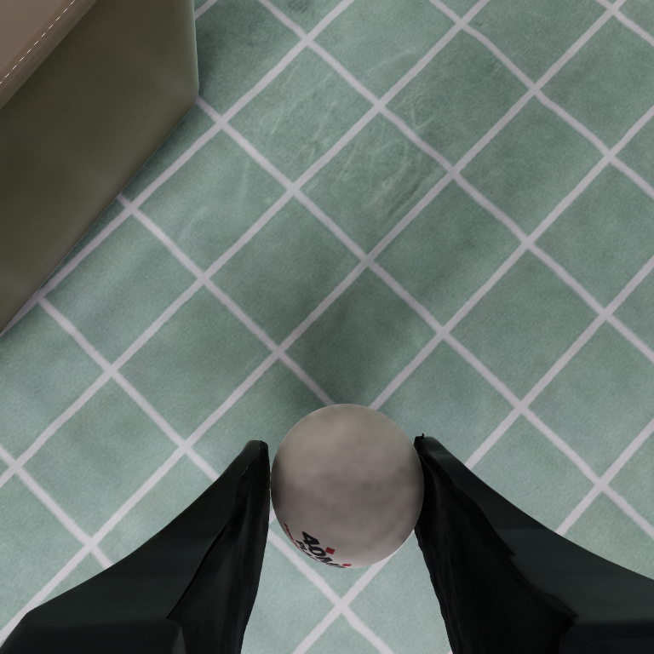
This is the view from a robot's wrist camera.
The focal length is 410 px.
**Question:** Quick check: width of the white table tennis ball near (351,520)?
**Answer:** ~3.7 cm

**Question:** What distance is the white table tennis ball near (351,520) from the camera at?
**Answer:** ~8.9 cm

